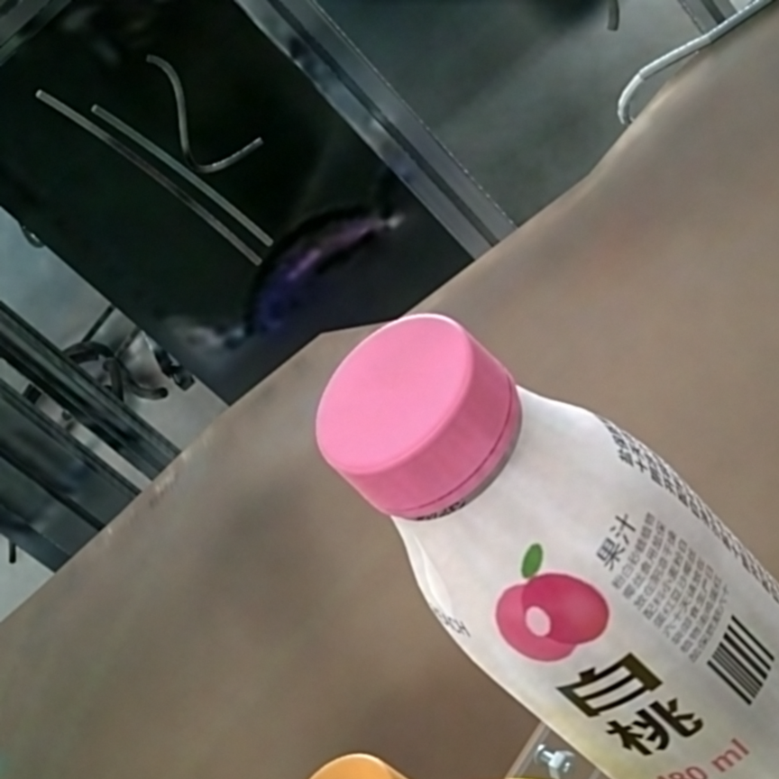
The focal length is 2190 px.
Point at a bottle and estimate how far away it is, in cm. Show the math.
Pixel: (774, 734)
Opposite edges: (577, 749), (757, 560)
Span in pixels = √((757 − 577)² + (749 − 560)²) = 261 px
Actual span ≈ 5.9 cm
Distance from the camera = focal length × actual span / span in pixels = 2190 × 5.9 / 261 = 49.5 cm
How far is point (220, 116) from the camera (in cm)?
183.9
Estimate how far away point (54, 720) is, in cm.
101.6
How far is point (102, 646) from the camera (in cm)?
102.6
